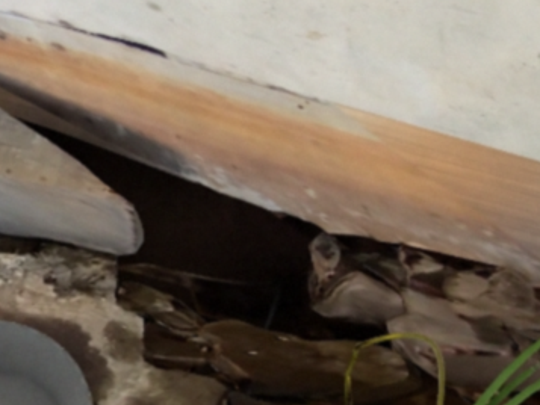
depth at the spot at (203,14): 2.10m
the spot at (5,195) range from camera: 2.36m
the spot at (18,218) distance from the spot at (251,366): 0.29m
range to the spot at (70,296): 2.39m
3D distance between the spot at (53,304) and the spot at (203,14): 0.43m
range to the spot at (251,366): 2.33m
